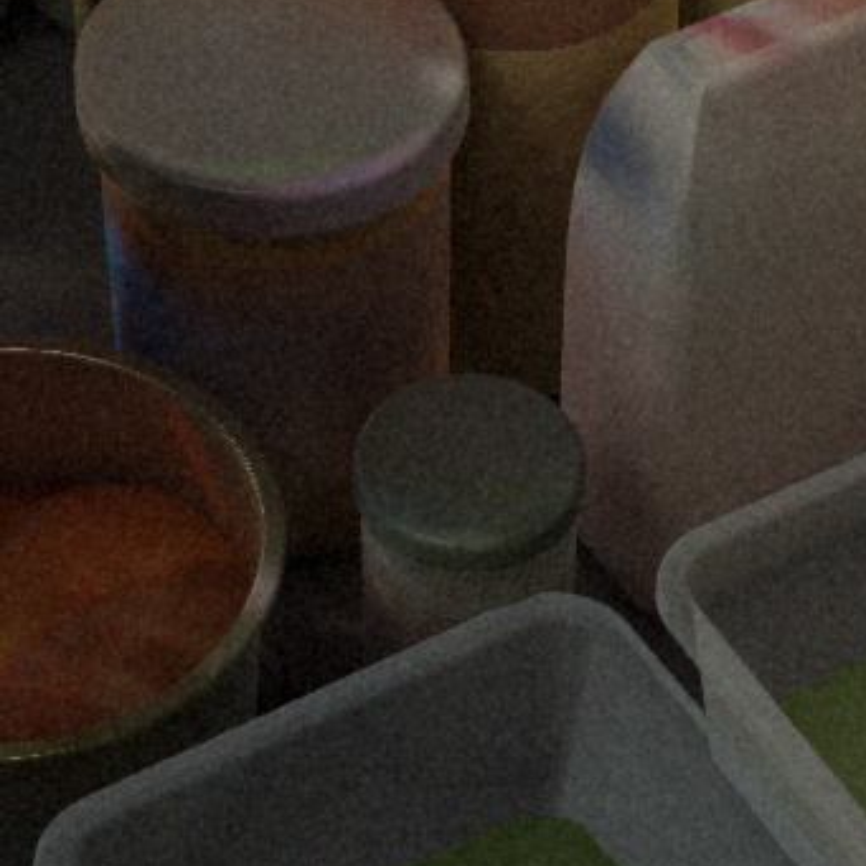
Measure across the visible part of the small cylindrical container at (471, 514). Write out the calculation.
True size ≈ 7.0 cm
Endpoints: (462, 373), (478, 616)
Apparent size = √((478 - 462)² + (616 - 373)²) = 244 px
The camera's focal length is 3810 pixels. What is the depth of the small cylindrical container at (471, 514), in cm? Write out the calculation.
Distance from the camera = focal length × true size / apparent size = 3810 × 7.0 / 244 = 109.3 cm
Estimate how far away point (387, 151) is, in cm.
105.2
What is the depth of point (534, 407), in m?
1.060
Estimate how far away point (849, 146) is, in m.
1.059
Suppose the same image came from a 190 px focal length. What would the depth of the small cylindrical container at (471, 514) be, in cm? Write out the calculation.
Distance from the camera = focal length × true size / apparent size = 190 × 7.0 / 244 = 5.5 cm
